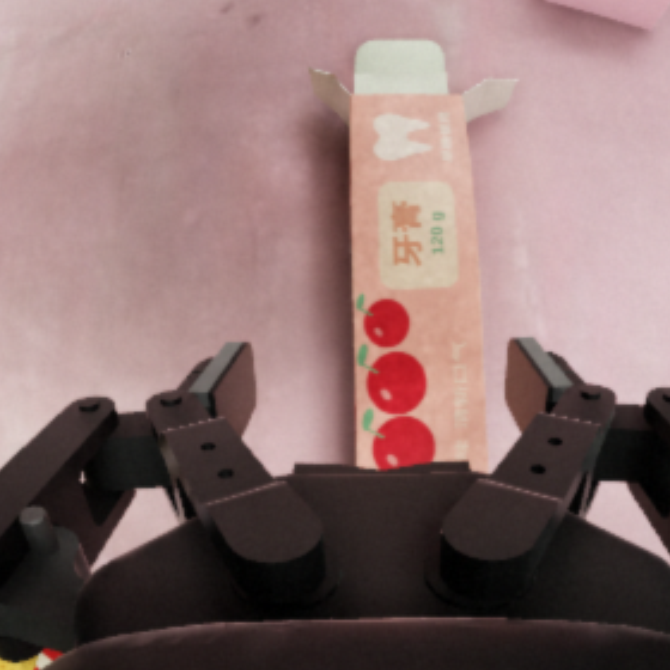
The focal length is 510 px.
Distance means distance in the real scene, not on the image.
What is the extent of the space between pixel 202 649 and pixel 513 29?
0.915 feet

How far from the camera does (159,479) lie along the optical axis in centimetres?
10.9

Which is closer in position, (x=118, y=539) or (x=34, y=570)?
(x=34, y=570)

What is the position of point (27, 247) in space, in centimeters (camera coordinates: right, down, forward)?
(-16.1, -3.9, 23.1)

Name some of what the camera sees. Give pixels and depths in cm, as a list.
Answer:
- toothpaste box (431, 415): 17.4 cm

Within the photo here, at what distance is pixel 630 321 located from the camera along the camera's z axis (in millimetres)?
204

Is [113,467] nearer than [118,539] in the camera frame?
Yes

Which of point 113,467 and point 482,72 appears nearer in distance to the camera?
point 113,467

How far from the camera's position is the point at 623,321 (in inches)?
8.05

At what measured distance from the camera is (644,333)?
8.00 inches

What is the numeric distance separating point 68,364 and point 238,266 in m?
0.10

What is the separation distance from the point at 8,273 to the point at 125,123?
101 mm

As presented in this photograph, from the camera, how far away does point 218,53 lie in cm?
23.0

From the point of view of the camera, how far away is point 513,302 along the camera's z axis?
0.21 metres

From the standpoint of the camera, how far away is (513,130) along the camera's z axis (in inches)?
8.46

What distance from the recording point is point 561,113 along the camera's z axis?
21.4 centimetres

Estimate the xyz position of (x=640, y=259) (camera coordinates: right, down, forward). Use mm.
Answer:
(141, -30, 206)

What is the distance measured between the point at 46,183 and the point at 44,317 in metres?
0.07
